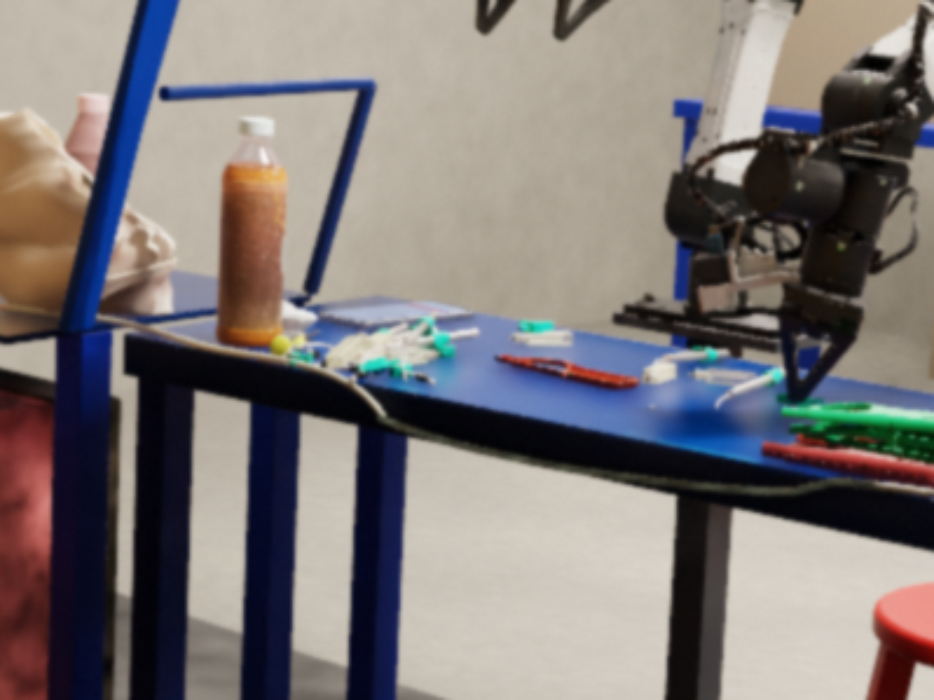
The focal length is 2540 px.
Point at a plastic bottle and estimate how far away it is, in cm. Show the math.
Position in the image: (258, 321)
Opposite edges: (248, 345), (255, 135)
Apparent size = sqrt((255 - 248)^2 + (345 - 135)^2) = 210 px
True size: about 19.5 cm
Distance = focal length * true size / apparent size = 2540 * 19.5 / 210 = 235.9 cm
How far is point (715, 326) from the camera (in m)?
2.58
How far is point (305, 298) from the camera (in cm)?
268.9
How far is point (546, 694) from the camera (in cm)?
381.2
